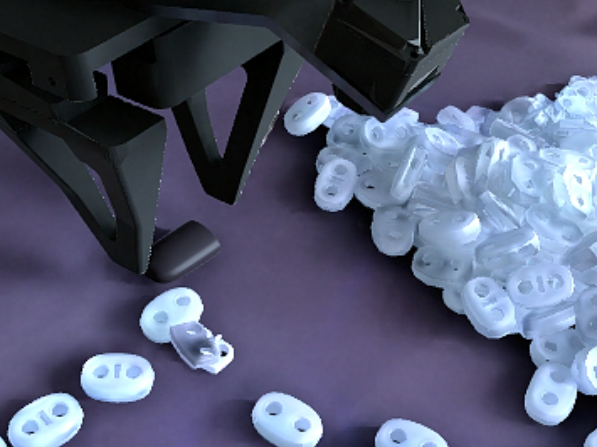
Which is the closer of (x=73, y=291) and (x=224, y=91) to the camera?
(x=73, y=291)

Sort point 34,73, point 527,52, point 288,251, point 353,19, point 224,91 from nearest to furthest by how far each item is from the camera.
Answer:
point 353,19 < point 34,73 < point 288,251 < point 224,91 < point 527,52

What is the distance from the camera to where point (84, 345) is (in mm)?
313

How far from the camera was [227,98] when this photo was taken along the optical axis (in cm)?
41.5

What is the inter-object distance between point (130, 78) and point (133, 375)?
99mm

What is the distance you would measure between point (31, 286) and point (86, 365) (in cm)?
4.6

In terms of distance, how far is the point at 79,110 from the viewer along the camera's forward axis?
0.264m

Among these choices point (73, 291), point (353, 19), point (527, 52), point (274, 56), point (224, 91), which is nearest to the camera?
point (353, 19)

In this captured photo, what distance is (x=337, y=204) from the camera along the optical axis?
0.362 metres

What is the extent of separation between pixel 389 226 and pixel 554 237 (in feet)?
0.198

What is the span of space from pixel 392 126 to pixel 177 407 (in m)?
0.148

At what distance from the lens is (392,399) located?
1.010 feet

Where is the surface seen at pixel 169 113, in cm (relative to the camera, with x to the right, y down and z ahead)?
(-5.5, -4.7, 40.4)

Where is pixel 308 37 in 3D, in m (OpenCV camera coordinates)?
(0.002, -0.046, 0.234)

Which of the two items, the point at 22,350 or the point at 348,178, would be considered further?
the point at 348,178

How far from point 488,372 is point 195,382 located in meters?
0.098

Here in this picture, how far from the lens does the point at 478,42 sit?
1.521 ft

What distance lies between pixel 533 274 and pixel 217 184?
0.117 meters

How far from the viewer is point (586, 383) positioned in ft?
1.005

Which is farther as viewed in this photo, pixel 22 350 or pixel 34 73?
pixel 22 350

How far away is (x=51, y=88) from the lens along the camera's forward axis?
0.241 m

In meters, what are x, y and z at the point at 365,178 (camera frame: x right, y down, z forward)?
(0.026, -0.017, 0.366)

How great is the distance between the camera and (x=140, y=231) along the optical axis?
11.60 inches
